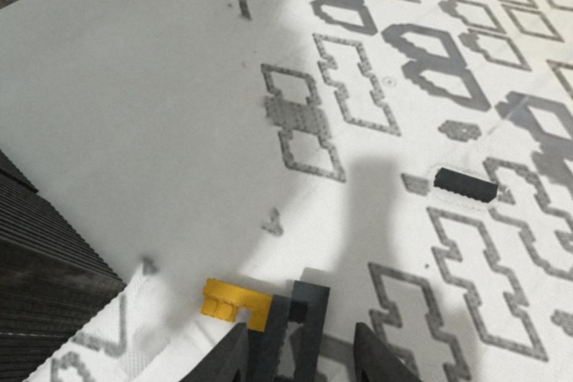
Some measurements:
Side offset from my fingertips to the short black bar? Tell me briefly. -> 0.087 metres to the right, approximately.
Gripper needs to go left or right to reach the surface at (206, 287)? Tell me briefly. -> Pretty sure it's left.
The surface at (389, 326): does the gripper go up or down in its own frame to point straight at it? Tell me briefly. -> You'd move down.
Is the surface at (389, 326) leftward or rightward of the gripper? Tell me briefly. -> Right, judging by the image.
